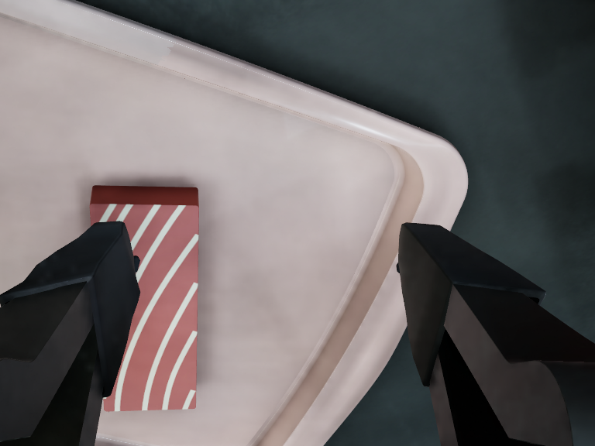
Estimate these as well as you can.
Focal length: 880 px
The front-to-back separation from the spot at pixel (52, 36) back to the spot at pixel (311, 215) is 36 millimeters.
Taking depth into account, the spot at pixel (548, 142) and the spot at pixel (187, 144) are 96 millimeters apart.
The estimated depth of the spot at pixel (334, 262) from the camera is 247 millimeters.
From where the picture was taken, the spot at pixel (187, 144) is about 220 millimeters away.
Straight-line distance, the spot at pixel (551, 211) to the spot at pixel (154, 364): 120 millimeters.
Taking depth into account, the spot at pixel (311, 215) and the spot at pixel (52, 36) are 82 millimeters apart.
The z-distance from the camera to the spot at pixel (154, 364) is 248 millimeters.
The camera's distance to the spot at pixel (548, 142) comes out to 236 millimeters.
